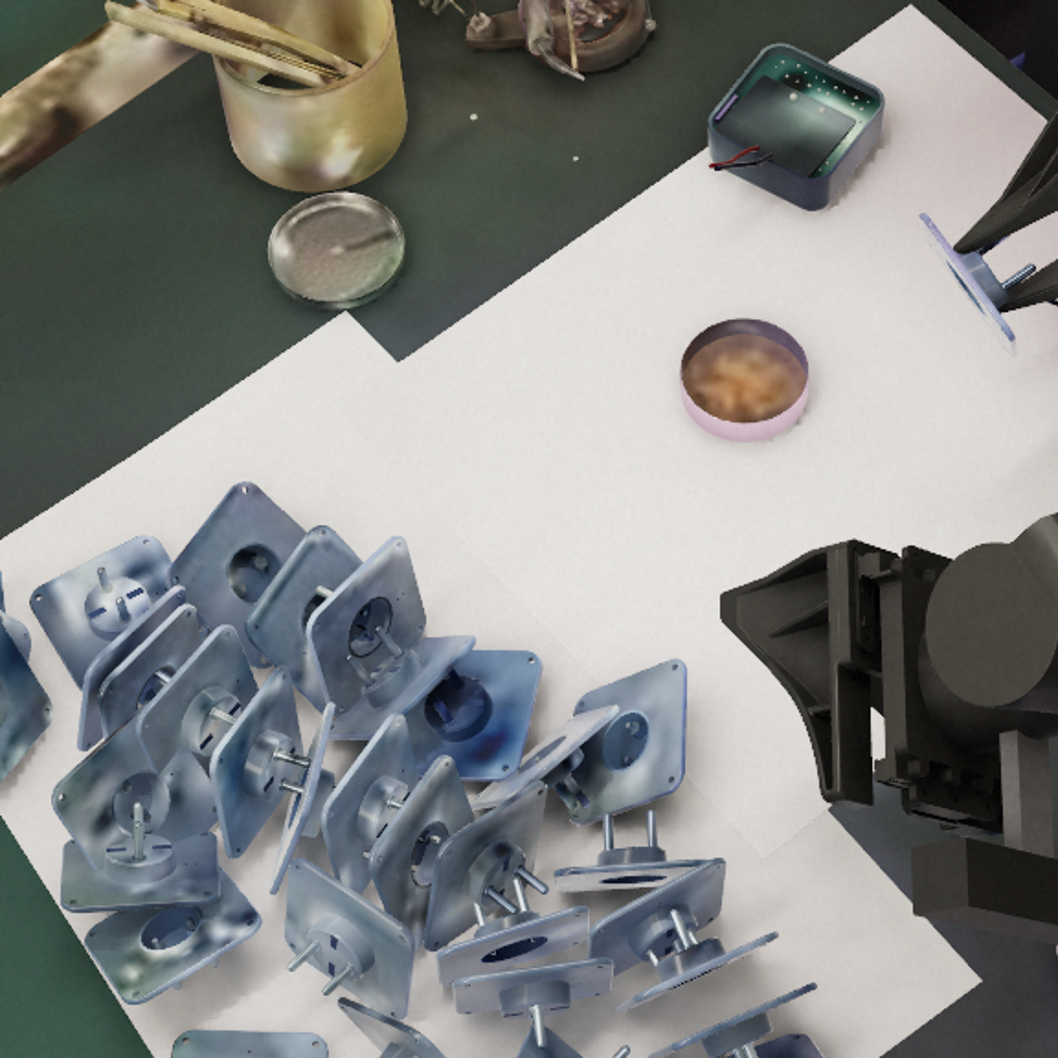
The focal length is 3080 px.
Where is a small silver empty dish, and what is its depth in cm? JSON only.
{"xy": [364, 261], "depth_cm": 149.7}
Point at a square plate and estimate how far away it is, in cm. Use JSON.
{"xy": [506, 831], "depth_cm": 128.0}
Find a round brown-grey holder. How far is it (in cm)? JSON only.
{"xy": [629, 45], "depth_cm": 155.4}
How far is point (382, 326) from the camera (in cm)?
147.9
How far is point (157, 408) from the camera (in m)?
1.45
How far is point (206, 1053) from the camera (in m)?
1.28
